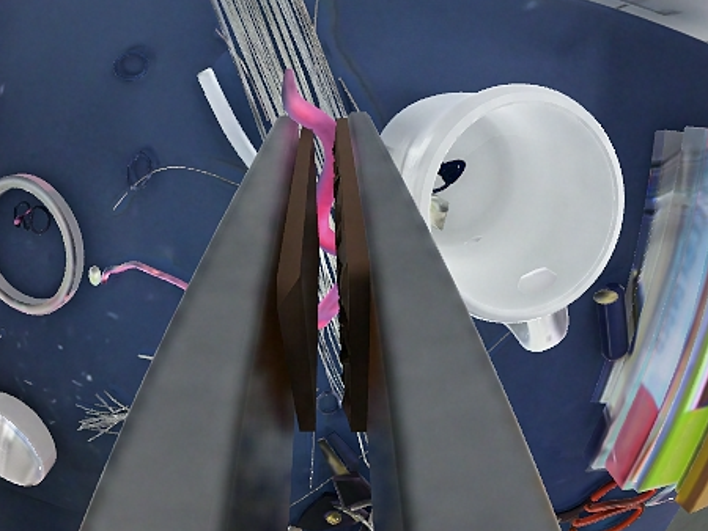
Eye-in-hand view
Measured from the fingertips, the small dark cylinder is 26.4 cm away.
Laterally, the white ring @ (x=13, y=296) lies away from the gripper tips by 20.7 cm to the left.
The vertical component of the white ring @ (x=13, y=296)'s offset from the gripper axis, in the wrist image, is 12.8 cm down.
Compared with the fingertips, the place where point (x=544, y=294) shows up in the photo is lower.
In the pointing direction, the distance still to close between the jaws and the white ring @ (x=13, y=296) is 11.0 cm.
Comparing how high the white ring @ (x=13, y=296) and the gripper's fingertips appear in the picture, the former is lower.
